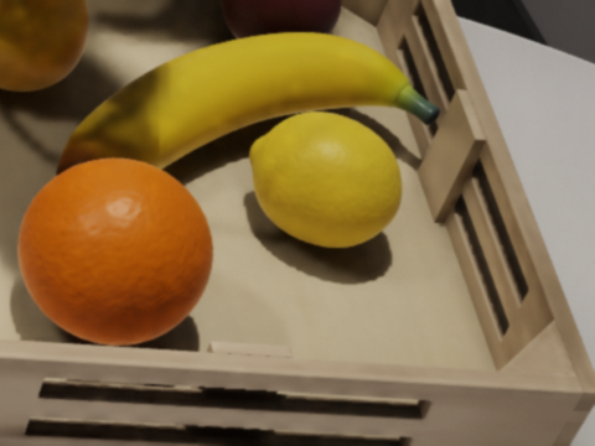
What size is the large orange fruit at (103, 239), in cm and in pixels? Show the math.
Physical size ≈ 7.1 cm
Edges: (47, 183), (183, 319)
Size in the image = sqrt((183 - 47)^2 + (319 - 183)^2) = 192 px
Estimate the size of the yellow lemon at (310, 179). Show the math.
Physical size ≈ 5.9 cm
Edges: (252, 179), (401, 179)
Size in the image = 401 - 252 = 149 px
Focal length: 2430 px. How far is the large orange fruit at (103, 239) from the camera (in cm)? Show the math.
Distance = focal length * physical size / size in the image = 2430 * 7.1 / 192 = 89.9 cm
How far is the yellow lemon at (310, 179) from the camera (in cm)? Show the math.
Distance = focal length * physical size / size in the image = 2430 * 5.9 / 149 = 96.2 cm
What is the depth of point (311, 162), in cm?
95.6
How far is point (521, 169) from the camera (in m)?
1.07
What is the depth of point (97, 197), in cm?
87.7
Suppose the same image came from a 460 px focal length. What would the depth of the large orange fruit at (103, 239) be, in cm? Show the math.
Distance = focal length * physical size / size in the image = 460 * 7.1 / 192 = 17.0 cm
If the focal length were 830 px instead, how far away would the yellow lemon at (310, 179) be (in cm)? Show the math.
Distance = focal length * physical size / size in the image = 830 * 5.9 / 149 = 32.9 cm
